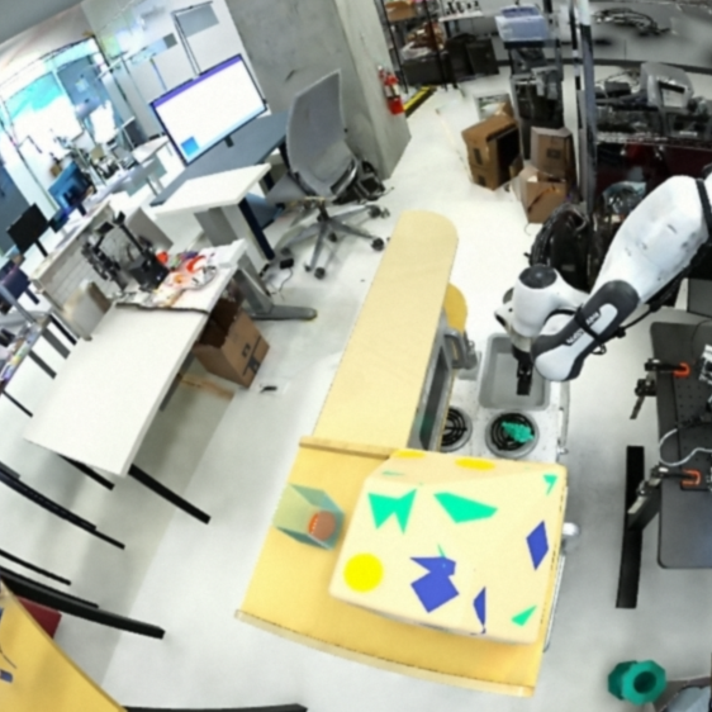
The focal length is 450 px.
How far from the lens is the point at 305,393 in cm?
208.0

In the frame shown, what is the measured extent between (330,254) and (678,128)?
208.4 centimetres

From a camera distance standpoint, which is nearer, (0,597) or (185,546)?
(0,597)

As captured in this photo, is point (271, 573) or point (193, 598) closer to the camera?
point (271, 573)

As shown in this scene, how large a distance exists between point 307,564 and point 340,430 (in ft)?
0.71

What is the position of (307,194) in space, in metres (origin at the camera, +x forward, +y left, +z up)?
(2.372, 0.281, 0.900)

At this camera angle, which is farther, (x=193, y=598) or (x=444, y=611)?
(x=193, y=598)

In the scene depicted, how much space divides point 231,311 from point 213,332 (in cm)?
27.3

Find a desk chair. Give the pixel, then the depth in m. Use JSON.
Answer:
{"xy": [328, 174], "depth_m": 2.433}

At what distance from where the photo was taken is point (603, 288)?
0.55 m

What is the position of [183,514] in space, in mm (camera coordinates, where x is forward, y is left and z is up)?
(1852, 800, -722)

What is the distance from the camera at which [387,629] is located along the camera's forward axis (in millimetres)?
455

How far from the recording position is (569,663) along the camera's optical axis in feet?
3.41

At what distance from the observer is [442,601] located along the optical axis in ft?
1.00

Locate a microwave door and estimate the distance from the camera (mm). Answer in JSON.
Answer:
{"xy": [435, 392], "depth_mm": 794}

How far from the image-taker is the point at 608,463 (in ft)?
4.62

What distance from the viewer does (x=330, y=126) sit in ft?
7.65

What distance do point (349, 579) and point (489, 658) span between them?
21.9cm

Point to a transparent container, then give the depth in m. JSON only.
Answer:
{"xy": [302, 502], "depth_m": 0.572}

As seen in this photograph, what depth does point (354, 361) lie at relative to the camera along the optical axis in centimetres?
76.2
